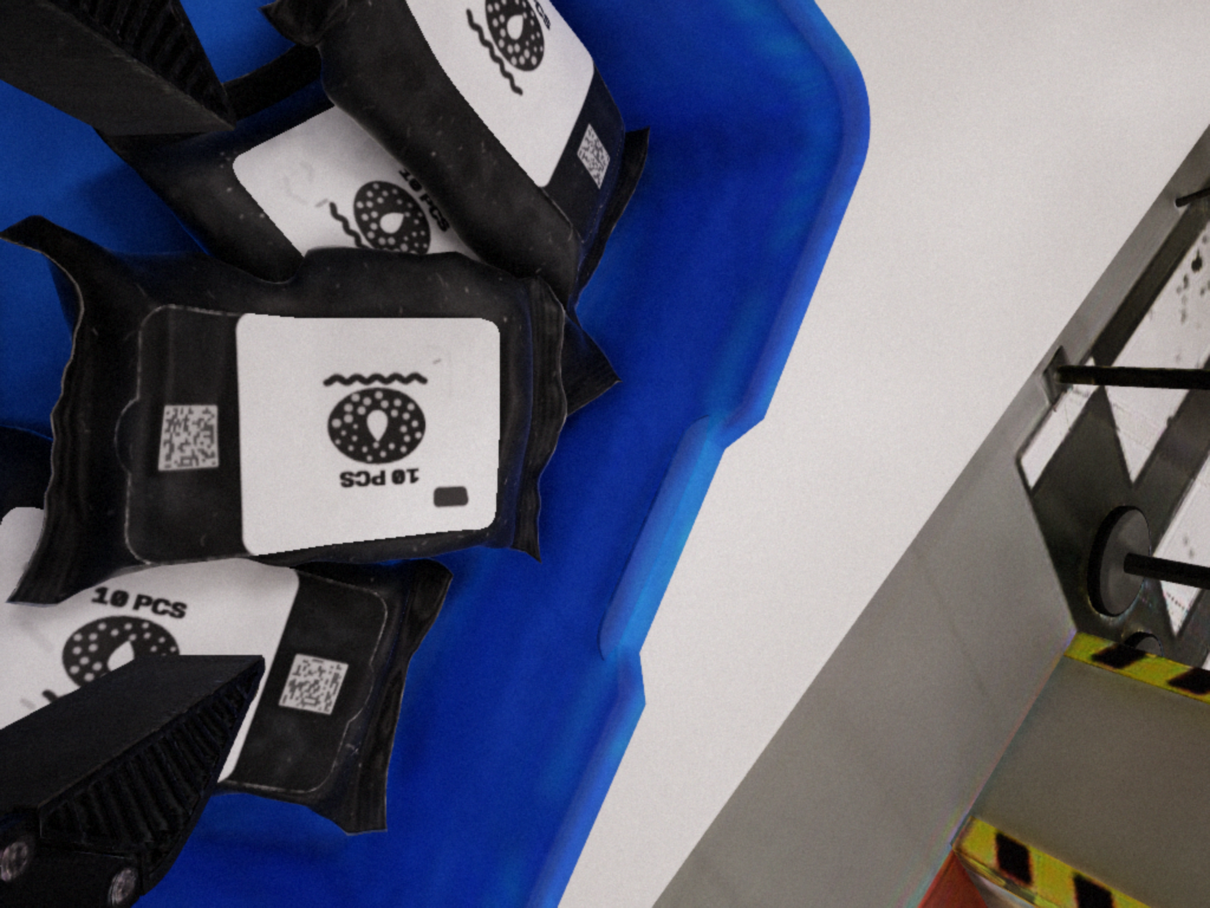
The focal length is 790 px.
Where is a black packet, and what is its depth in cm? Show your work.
Pixel: (408, 400)
Opposite edges: (52, 411), (567, 404)
Apparent span = sqrt((567 - 52)^2 + (411 - 404)^2) = 515 px
Actual span: about 12.4 cm
Depth = focal length * actual span / apparent span = 790 * 12.4 / 515 = 19.0 cm
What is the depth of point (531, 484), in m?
0.241
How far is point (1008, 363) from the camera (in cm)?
46.5
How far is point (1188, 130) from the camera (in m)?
0.563
